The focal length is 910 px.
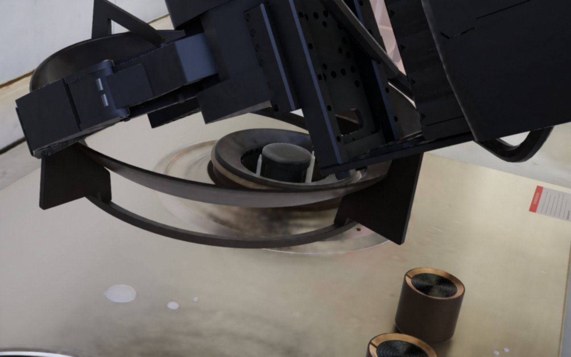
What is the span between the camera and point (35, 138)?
1.348 ft

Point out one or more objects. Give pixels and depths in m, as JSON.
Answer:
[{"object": "stove knob", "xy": [437, 307], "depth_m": 0.579}, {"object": "black pot support", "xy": [376, 210], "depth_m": 0.506}]

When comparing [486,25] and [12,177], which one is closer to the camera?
[486,25]

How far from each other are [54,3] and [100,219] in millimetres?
270

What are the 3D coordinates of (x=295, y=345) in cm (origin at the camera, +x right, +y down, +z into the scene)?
(0.6, 10.5, 57.2)

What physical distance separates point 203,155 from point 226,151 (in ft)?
0.201

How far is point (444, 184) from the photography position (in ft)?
2.772

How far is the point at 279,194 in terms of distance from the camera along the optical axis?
461 mm

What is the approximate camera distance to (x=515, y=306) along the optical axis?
2.152 feet

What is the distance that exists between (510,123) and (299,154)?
1.782ft

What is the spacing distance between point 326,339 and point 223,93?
26.8 cm

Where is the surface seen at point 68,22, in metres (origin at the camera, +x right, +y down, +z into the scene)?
(-0.213, -0.153, 0.889)

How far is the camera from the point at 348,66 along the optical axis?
36.2 centimetres

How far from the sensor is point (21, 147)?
2.672 feet

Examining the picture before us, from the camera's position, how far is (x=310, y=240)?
1.673 feet

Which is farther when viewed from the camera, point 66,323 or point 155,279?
point 155,279

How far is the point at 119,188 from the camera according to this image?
740 mm

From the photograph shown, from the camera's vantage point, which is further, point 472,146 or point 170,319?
point 472,146
